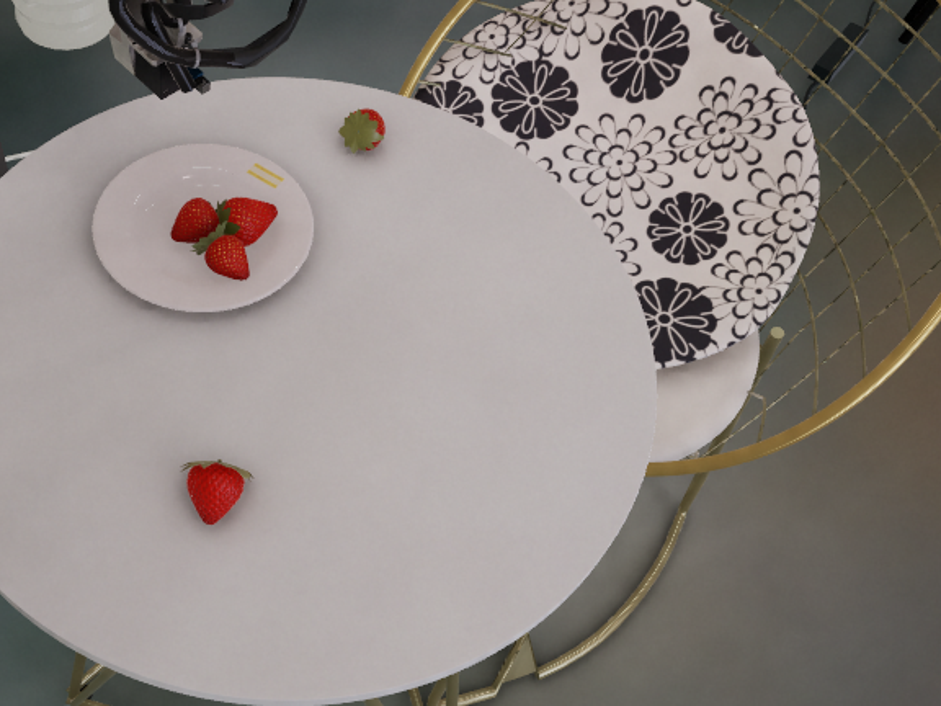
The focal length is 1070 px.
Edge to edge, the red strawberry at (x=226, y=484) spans 0.036 meters.
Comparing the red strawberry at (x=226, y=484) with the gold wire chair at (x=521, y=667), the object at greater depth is the gold wire chair.
